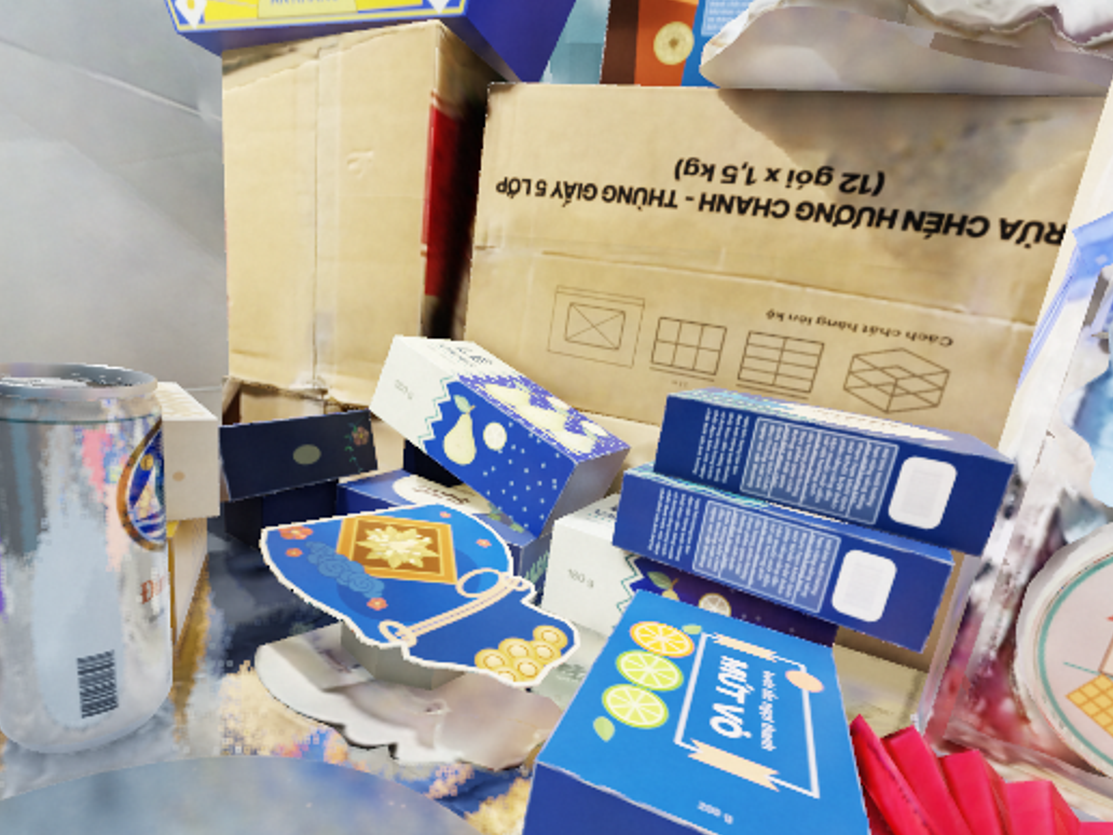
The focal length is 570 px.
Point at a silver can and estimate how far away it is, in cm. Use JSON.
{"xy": [98, 456], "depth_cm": 18.3}
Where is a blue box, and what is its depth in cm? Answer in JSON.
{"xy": [753, 762], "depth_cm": 18.3}
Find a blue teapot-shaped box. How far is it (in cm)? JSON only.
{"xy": [426, 616], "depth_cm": 23.9}
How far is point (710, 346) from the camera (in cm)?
39.3
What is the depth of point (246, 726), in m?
0.232
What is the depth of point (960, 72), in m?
0.301
